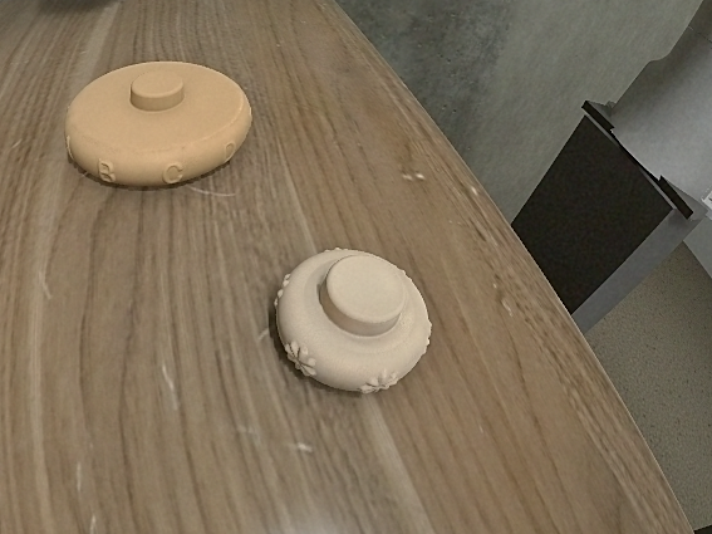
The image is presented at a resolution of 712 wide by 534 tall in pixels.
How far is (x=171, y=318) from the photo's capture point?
13.5 cm

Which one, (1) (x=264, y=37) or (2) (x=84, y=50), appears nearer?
(2) (x=84, y=50)

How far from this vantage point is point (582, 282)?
0.423 metres

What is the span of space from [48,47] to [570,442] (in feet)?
1.237

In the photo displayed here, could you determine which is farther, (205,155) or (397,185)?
(397,185)

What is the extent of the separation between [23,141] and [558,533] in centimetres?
28.2

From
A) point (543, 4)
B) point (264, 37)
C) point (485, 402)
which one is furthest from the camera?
point (543, 4)

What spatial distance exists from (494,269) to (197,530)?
15.9cm

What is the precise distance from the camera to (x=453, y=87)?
0.856m

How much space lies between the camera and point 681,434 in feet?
3.928

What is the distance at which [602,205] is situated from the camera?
38.6 centimetres

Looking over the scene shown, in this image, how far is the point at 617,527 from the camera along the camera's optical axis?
119 mm

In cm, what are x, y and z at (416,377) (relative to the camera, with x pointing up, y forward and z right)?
(-3.8, 14.5, 2.0)

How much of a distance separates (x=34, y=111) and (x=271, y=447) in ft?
0.692

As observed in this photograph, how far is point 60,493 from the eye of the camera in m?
0.090

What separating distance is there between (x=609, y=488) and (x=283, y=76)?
11.07 inches

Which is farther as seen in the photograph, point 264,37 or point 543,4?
point 543,4

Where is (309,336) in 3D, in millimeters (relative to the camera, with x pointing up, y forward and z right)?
(-20, 125, -14)

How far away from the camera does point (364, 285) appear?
0.130 m

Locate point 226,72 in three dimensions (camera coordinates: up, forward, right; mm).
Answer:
(119, 241, -83)

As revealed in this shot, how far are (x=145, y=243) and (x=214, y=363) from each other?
2.22 inches

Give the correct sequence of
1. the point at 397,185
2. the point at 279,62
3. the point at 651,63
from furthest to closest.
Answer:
the point at 651,63, the point at 279,62, the point at 397,185

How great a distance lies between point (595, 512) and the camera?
12.2 centimetres
